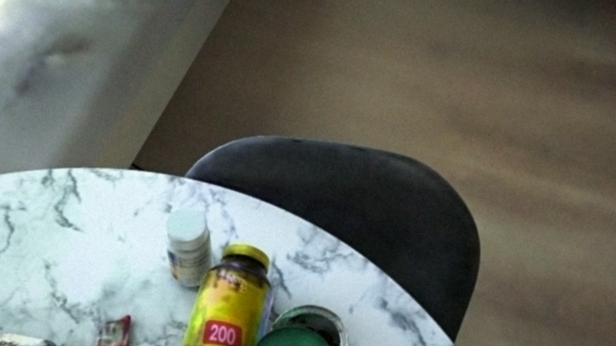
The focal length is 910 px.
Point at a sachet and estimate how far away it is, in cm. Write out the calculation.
Pixel: (109, 333)
Edges: (96, 334), (128, 336)
Size in the image = √((128 - 96)² + (336 - 334)²) = 32 px
Real size ≈ 3.6 cm
Distance = focal length × real size / size in the image = 910 × 3.6 / 32 = 102.4 cm
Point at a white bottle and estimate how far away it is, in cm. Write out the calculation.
Pixel: (184, 242)
Edges: (166, 250), (210, 243)
Size in the image = √((210 - 166)² + (250 - 243)²) = 45 px
Real size ≈ 5.0 cm
Distance = focal length × real size / size in the image = 910 × 5.0 / 45 = 101.1 cm
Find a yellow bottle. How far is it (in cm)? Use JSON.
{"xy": [225, 308], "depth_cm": 96.8}
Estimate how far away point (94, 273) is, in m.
1.081
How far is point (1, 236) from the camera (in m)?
1.107
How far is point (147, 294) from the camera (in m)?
1.067
